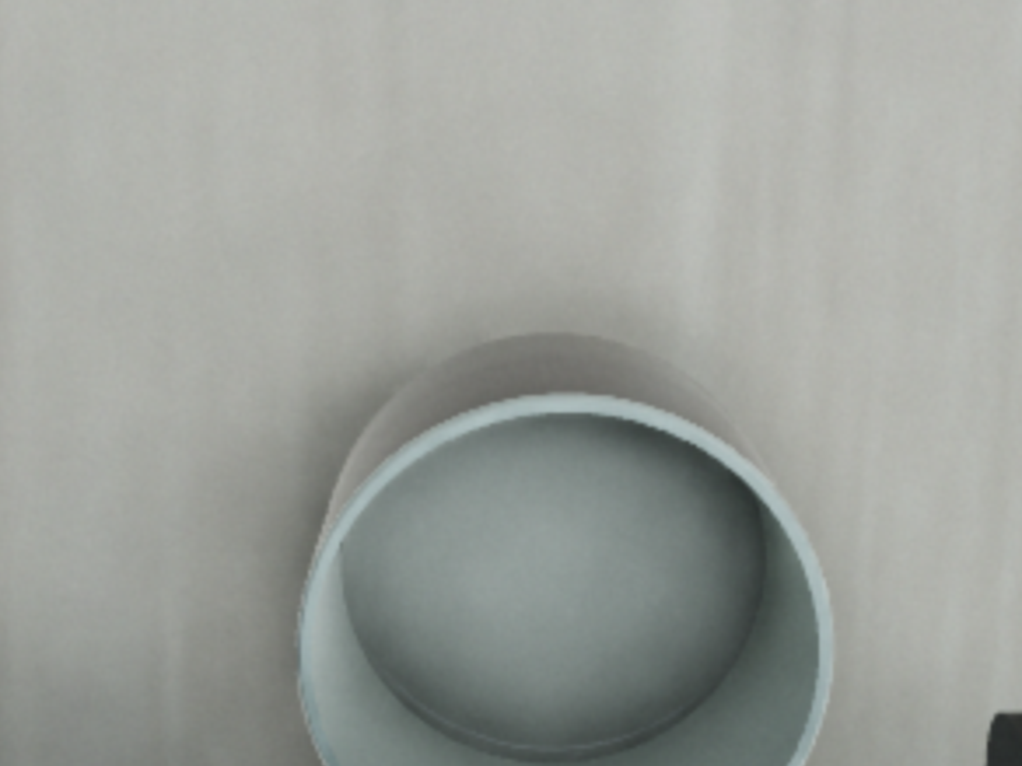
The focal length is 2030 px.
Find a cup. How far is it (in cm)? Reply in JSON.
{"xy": [659, 680], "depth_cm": 25.8}
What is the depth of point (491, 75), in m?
0.245
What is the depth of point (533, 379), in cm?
22.2
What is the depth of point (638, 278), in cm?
25.1
